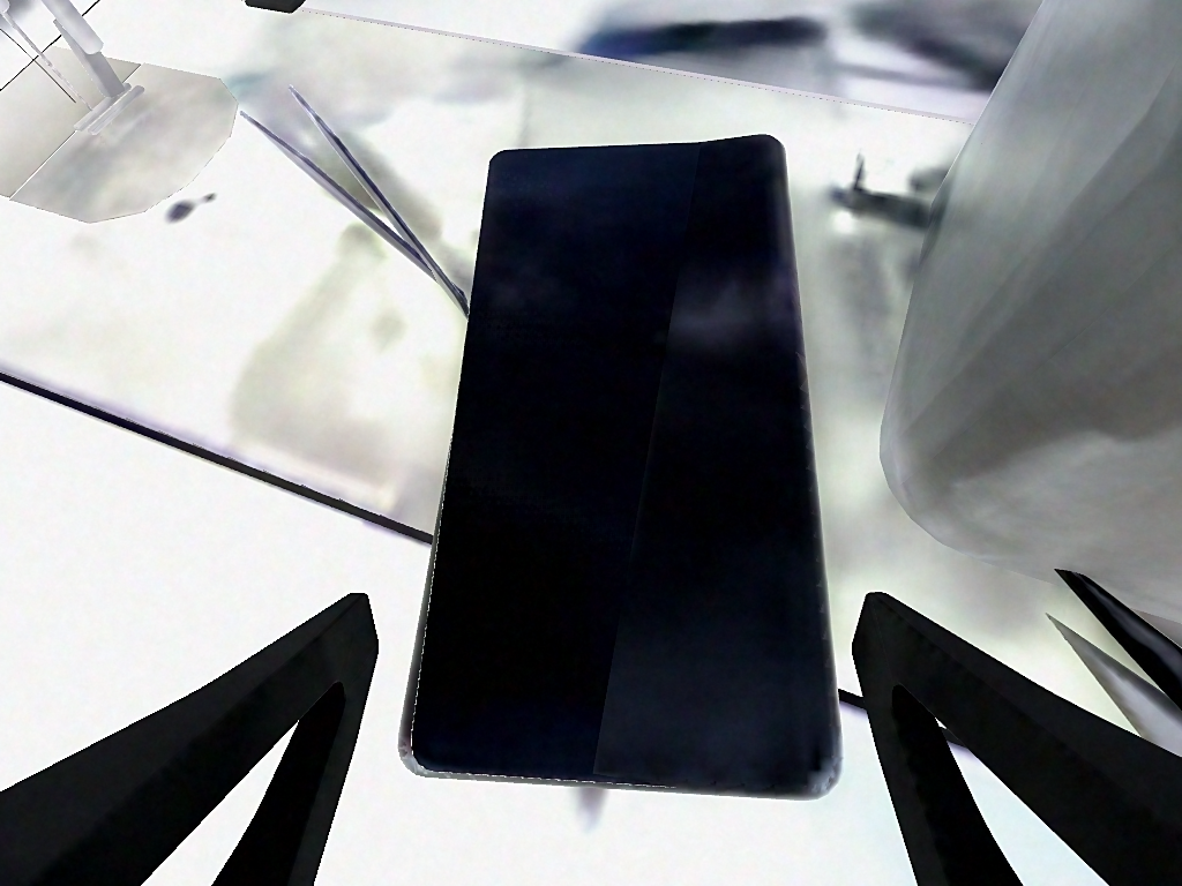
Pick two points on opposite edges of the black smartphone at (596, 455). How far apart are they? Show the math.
True size ≈ 8.4 cm
Endpoints: (449, 447), (816, 469)
Size in the image = sqrt((816 - 449)^2 + (469 - 447)^2) = 368 px
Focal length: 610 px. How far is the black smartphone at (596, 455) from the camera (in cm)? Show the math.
Depth = focal length * true size / size in the image = 610 * 8.4 / 368 = 13.9 cm
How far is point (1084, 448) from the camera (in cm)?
9.0
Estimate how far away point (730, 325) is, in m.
0.153
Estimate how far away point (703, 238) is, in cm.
16.7
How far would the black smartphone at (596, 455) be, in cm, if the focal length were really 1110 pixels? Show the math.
Depth = focal length * true size / size in the image = 1110 * 8.4 / 368 = 25.3 cm
